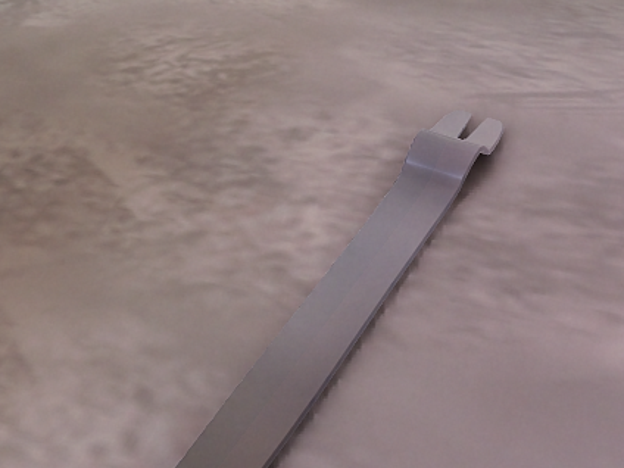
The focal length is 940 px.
Q: camera to the spot at pixel (409,167) distance pls
I need it in centimeters.
A: 35cm.
Q: Do you think the spot at pixel (240,434) or the spot at pixel (353,325) is closer to the camera?
A: The spot at pixel (240,434).
Q: Is the spot at pixel (303,390) farther from the camera than the spot at pixel (381,271), or is it the other way around?
A: The spot at pixel (381,271).
Q: how far apart the spot at pixel (240,434) and the spot at pixel (353,325)
I need it in centimeters.
A: 5cm.
Q: Estimate depth: the spot at pixel (343,280). I need it in centimeters.
A: 30cm.
Q: What's the depth of the spot at pixel (308,315) in this frame, in centimeters?
A: 28cm.
